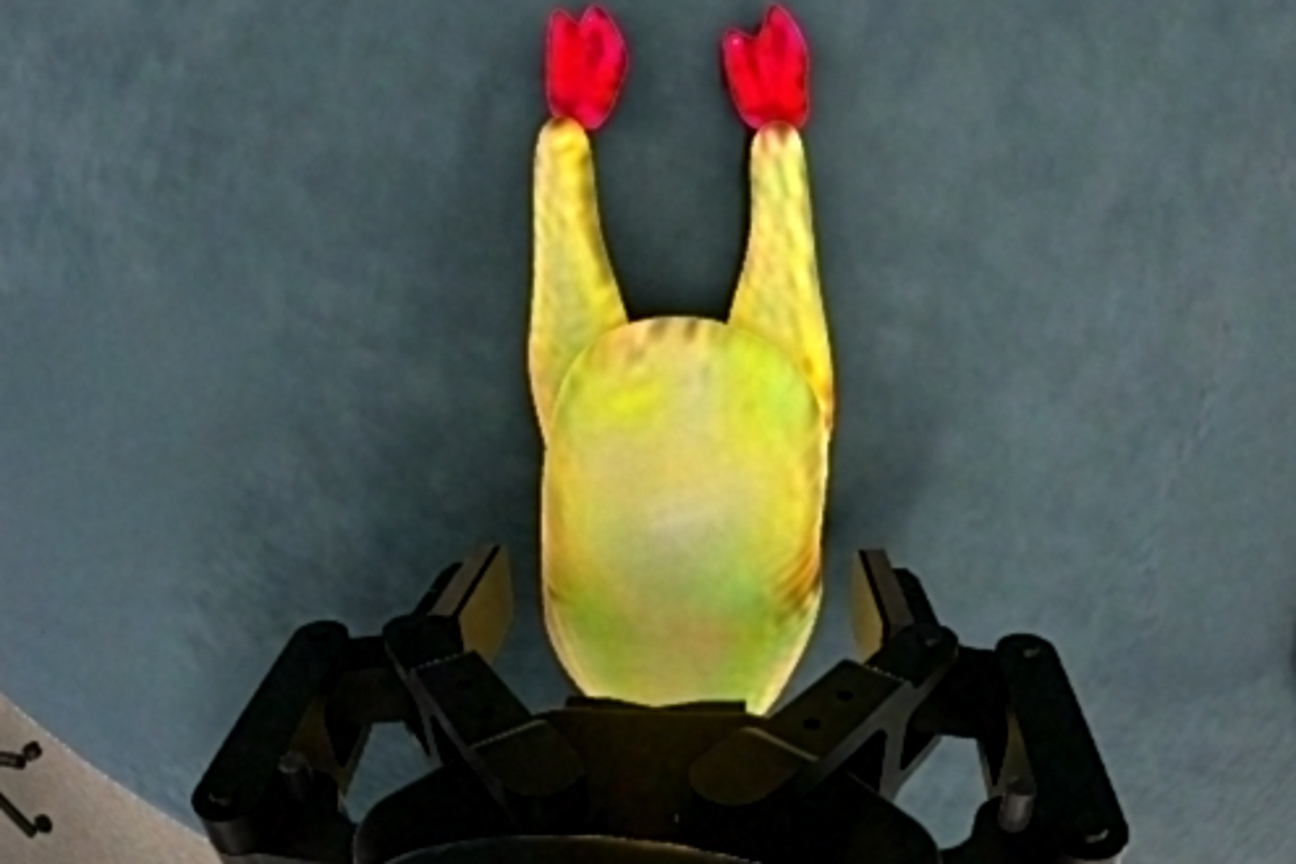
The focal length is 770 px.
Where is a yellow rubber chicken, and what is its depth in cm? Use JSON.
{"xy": [695, 603], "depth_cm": 15.7}
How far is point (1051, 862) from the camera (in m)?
0.082
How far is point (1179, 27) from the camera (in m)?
0.186
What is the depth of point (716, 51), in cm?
19.0
